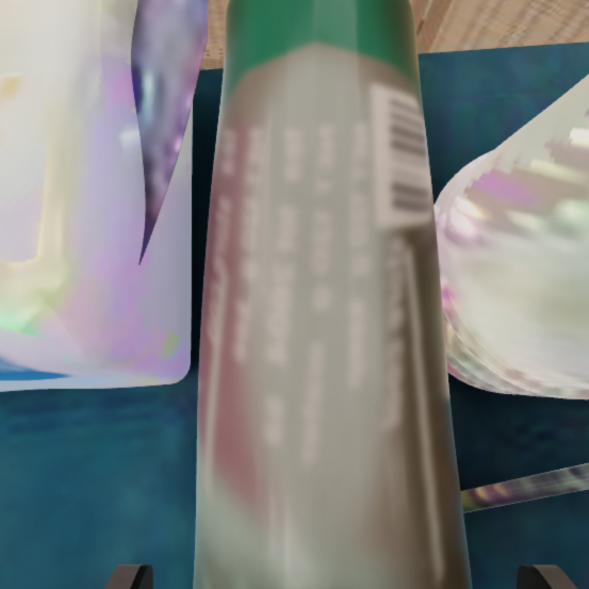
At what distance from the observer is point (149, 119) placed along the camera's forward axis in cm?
8.9

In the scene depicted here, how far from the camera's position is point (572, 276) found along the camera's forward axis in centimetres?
7.8

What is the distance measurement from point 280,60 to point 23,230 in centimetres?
6.9

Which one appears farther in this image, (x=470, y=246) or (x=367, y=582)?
(x=470, y=246)

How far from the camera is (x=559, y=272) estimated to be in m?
0.080

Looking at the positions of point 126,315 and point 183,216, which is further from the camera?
point 183,216

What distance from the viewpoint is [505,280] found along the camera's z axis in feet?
0.307

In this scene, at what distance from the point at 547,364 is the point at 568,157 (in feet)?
0.165

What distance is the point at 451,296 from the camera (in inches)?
4.69

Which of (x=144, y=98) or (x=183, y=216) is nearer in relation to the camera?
(x=144, y=98)

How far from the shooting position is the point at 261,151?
9.8 cm

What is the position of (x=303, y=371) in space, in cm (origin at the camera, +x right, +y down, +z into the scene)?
(0.2, 1.5, 8.5)

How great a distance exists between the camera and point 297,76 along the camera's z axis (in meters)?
0.098

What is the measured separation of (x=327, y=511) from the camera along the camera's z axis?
0.262 feet

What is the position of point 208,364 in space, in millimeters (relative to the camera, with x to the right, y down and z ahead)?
(-20, 16, 99)

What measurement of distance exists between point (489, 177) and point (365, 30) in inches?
1.83
